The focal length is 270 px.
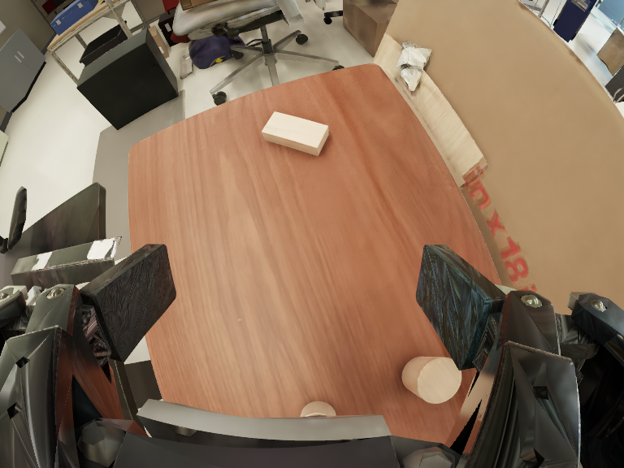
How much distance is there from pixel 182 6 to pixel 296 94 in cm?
93.2

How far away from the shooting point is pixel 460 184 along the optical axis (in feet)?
0.837

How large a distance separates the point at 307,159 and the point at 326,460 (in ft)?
0.831

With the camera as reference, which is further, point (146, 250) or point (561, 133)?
point (561, 133)

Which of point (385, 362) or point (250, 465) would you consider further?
point (385, 362)

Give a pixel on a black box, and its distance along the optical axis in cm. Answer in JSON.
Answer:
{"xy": [112, 80], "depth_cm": 98.1}

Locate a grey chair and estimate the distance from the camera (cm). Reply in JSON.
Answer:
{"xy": [232, 20], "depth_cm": 73.3}

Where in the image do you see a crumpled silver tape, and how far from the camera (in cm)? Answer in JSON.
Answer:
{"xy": [418, 59], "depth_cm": 25.3}

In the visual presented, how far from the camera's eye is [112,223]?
109.4 centimetres

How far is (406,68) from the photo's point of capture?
0.904 feet

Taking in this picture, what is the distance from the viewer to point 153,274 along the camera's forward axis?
2.90 inches

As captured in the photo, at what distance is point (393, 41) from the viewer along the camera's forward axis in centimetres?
27.7

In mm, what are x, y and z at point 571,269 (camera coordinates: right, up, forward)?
(214, -29, 150)

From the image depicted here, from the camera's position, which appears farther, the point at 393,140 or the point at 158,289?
the point at 393,140

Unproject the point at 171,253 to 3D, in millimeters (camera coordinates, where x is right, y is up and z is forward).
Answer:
(-136, -18, 238)

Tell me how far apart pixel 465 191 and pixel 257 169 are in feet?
0.708

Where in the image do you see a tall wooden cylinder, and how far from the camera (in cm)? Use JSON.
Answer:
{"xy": [444, 376], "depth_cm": 13.9}

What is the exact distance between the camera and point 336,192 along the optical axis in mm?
244

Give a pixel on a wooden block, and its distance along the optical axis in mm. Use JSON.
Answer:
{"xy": [288, 128], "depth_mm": 251}

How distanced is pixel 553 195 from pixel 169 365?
1.193 feet

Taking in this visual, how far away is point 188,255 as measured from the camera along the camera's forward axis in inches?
9.30

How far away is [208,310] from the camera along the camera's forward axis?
0.723ft
